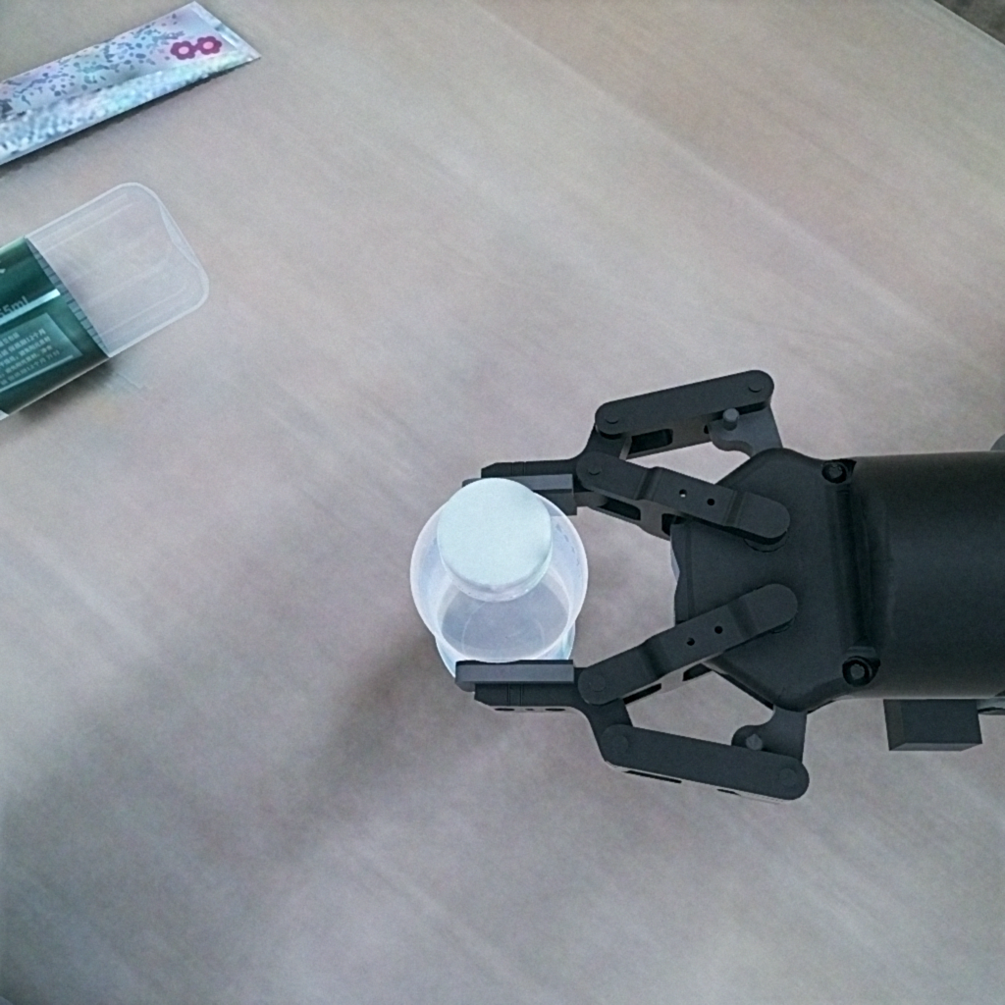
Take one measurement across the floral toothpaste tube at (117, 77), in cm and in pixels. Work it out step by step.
Actual size: about 3.8 cm
Edges: (102, 42), (130, 108)
Size in the image = sqrt((130 - 102)^2 + (108 - 42)^2) = 72 px
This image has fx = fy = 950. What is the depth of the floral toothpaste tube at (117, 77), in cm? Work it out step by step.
Depth = focal length * actual size / size in the image = 950 * 3.8 / 72 = 50.1 cm
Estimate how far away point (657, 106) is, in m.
0.52
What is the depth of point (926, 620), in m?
0.26
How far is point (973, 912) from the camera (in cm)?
40.8
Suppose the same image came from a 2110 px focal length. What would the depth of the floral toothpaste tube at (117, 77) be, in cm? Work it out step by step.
Depth = focal length * actual size / size in the image = 2110 * 3.8 / 72 = 111.4 cm
